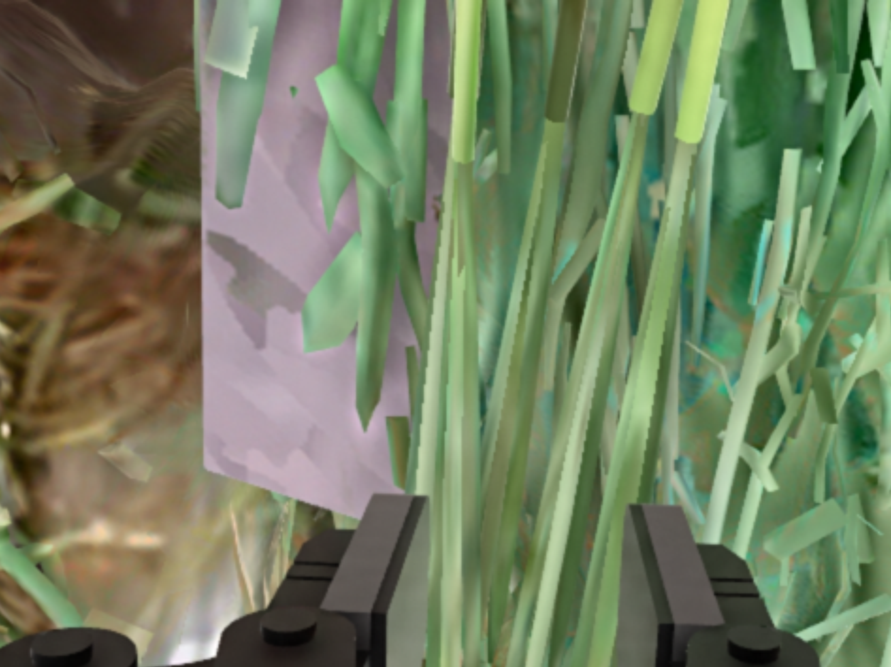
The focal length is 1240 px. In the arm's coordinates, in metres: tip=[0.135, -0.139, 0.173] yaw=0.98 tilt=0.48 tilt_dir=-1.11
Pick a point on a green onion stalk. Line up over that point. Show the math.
Green onion stalk: pixel (460, 306)
Going straight down, the gripper lands at: (716, 95)
Offset right in the image ≈ -0.048 m
Offset up in the image ≈ -0.047 m
Image right, in the arm's axes = (cos(yaw), sin(yaw)) = (cos(0.98), sin(0.98)) = (0.557, 0.830)
Image up, in the arm's axes = (-sin(yaw), cos(yaw)) = (-0.830, 0.557)
Move = offset right * image right + offset up * image up = -0.048 * (0.557, 0.830) + (-0.047) * (-0.830, 0.557) = (0.012, -0.066) m
New position = tip + move = (0.135, -0.139) + (0.012, -0.066) = (0.147, -0.205) m
Length of the move = sqrt(0.012^2 + (-0.066)^2) = 0.067 m
Lined up before moving (within 0.02 m)? 0.067 >= 0.02, so no
